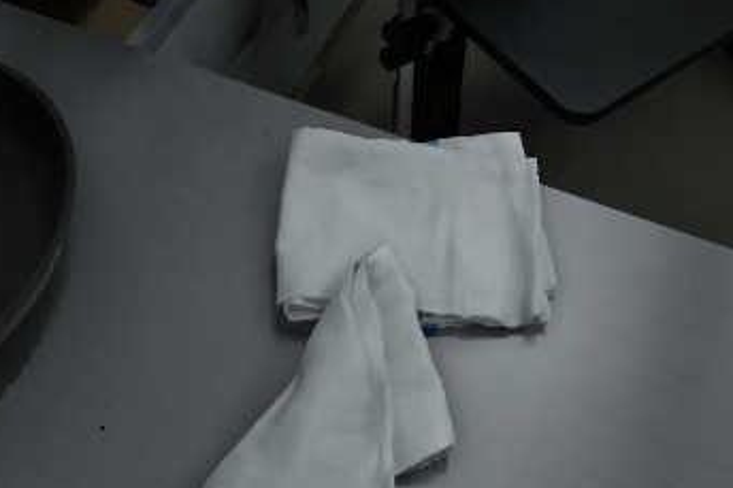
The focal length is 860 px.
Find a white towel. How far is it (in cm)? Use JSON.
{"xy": [474, 209], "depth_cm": 62.7}
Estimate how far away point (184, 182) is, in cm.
67.1
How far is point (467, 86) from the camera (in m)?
1.942
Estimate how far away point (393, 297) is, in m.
0.570
